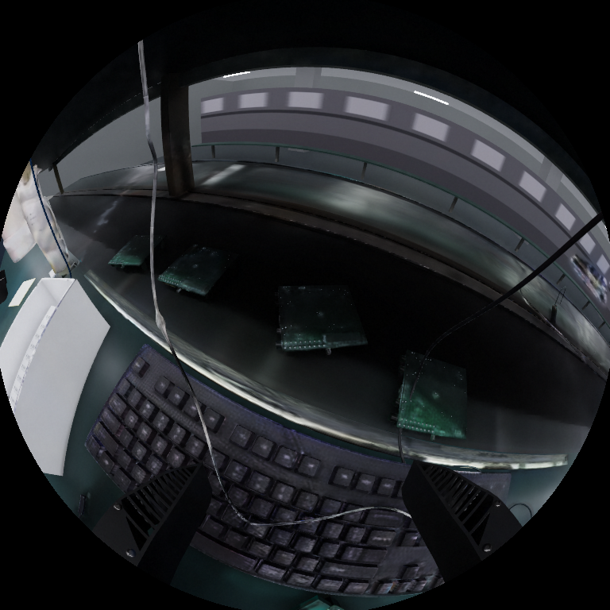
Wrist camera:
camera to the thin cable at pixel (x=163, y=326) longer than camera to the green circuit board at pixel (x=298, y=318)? no
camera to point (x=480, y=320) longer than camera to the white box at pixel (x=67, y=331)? yes
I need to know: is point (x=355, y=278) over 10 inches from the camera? yes
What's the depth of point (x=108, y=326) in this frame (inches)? 8.0 inches
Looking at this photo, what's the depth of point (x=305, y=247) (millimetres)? 367 millimetres
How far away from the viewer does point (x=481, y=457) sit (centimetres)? 14.2 centimetres
